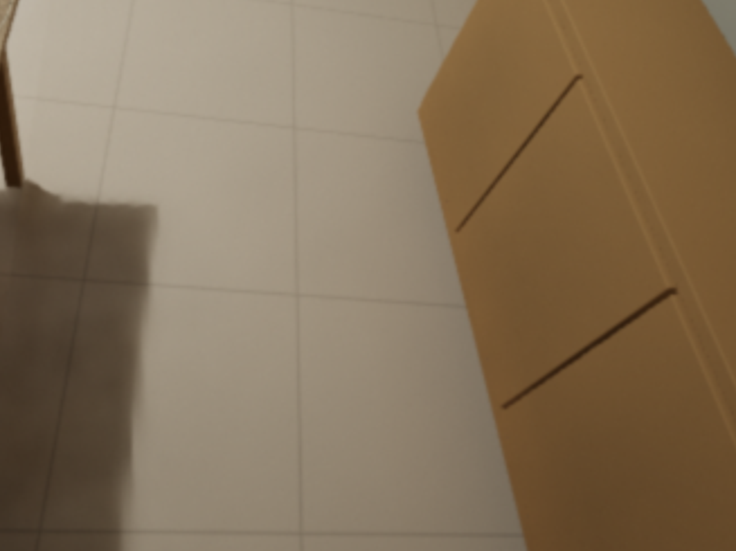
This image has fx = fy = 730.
Operator: Camera-to-pixel [187, 77] range in m?
Robot: Approx. 2.23m
Operator: whether pixel [669, 205] is farther from the viewer than pixel [476, 423]
Answer yes or no.
Robot: No
Operator: Taking depth into account, what's the distance between pixel [476, 423] and pixel [489, 23] in m?
Robot: Approx. 1.05m
Operator: Tell which is farther away: pixel [653, 142] or pixel [149, 345].
Robot: Pixel [149, 345]
Operator: What is the depth value of pixel [250, 232] in m?
Robot: Approx. 2.05m
Operator: How far is pixel [489, 23] from where the picture was taken in m?
Robot: Approx. 1.91m
Operator: Report the point-to-point distance between pixel [669, 205] and pixel [653, 142]. Measure in m.
Robot: Approx. 0.15m
